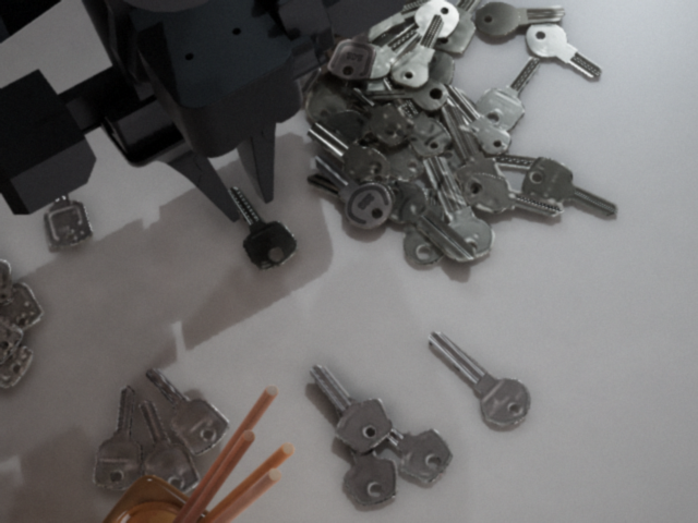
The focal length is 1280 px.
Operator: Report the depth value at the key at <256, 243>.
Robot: 599 mm
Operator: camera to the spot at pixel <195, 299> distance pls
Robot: 591 mm
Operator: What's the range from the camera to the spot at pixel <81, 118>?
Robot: 525 mm
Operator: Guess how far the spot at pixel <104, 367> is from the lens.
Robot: 579 mm
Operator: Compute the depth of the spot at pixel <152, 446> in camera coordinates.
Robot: 565 mm
